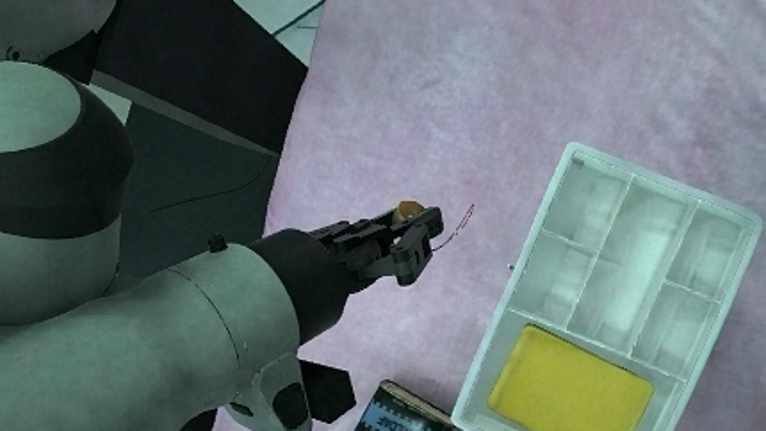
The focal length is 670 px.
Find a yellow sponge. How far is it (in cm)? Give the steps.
Location: (572, 389)
Endpoints: (505, 363), (634, 429)
Apparent span = √((634 - 505)² + (429 - 363)²) = 145 px
Real span ≈ 9.5 cm
Depth = focal length · real span / apparent span = 670 · 9.5 / 145 = 43.9 cm
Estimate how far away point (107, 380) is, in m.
0.33
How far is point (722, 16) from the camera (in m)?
0.66
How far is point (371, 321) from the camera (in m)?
0.73
